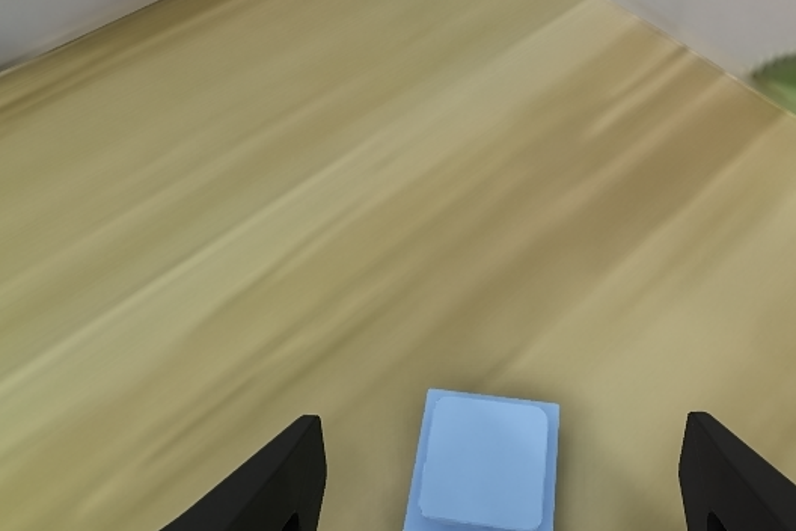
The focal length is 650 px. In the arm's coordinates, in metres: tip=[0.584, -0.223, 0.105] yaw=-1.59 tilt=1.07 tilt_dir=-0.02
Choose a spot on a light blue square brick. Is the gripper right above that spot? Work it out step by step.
Light blue square brick: at (508, 512)
Spot straight below the gripper: (497, 490)
Gap right in the image ≈ 0.002 m
Gap up in the image ≈ -0.004 m
Image right, in the arm's axes = (cos(yaw), sin(yaw)) = (cos(-1.59), sin(-1.59)) = (-0.019, -1.000)
Image up, in the arm's axes = (-sin(yaw), cos(yaw)) = (1.000, -0.019)
Move = gap right × image right + gap up × image up = 0.002 × (-0.019, -1.000) + (-0.004) × (1.000, -0.019) = (-0.004, -0.002) m
New position = tip + move = (0.584, -0.223) + (-0.004, -0.002) = (0.580, -0.225) m
Distance to move = √((-0.004)² + (-0.002)²) = 0.004 m
Lined up (within 0.02 m)? 0.004 < 0.02, so yes
